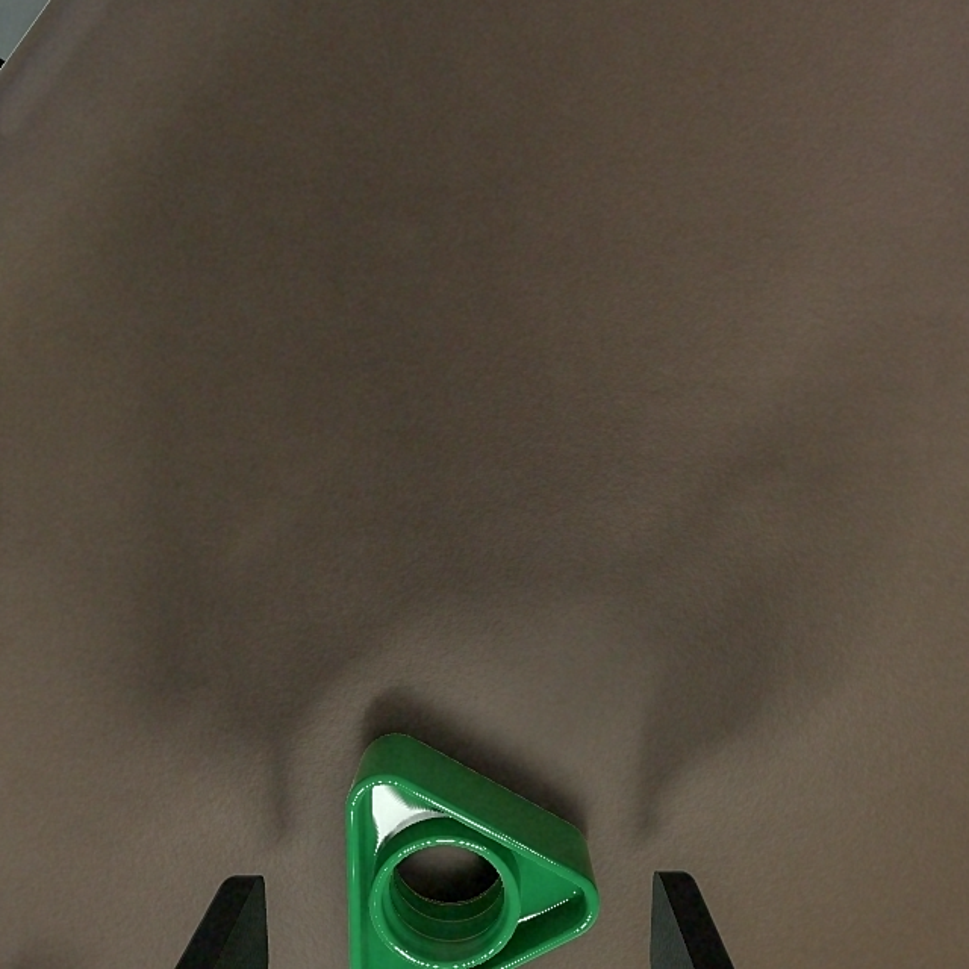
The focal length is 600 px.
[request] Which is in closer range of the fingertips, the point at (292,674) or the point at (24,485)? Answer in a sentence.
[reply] If you compare the point at (292,674) and the point at (24,485), the one nearest the gripper jaws is the point at (292,674).
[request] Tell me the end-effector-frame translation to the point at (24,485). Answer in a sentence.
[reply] It's 3.3 inches left, 2.9 inches up and 0.5 inches forward in the gripper's frame.
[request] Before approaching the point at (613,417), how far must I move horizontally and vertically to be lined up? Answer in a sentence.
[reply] To face the point at (613,417) head-on, the hand should translate 1.1 inches right and 3.4 inches up.
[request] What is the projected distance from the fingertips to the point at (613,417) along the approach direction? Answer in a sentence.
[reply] To be level with the point at (613,417), the gripper must still advance 0.4 inches.
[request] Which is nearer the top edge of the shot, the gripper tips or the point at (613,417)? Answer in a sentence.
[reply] The point at (613,417) is closer to the top edge than the gripper tips.
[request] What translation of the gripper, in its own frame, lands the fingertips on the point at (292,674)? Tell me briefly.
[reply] Go 1.3 inches left, 1.4 inches up and 0.5 inches forward.
